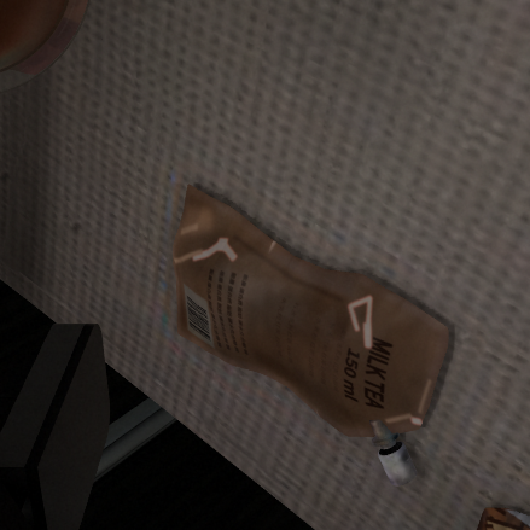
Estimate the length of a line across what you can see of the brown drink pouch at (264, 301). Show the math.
Physical size: about 17.9 cm
Endpoints: (172, 248), (430, 399)
Apparent size = sqrt((430 - 172)^2 + (399 - 248)^2) = 299 px
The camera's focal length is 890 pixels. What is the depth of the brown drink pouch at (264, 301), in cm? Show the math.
Depth = focal length * physical size / apparent size = 890 * 17.9 / 299 = 53.3 cm
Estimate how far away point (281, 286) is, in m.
0.502
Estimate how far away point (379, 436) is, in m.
0.503
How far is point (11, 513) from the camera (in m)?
0.101
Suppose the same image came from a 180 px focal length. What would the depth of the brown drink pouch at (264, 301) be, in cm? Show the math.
Depth = focal length * physical size / apparent size = 180 * 17.9 / 299 = 10.8 cm
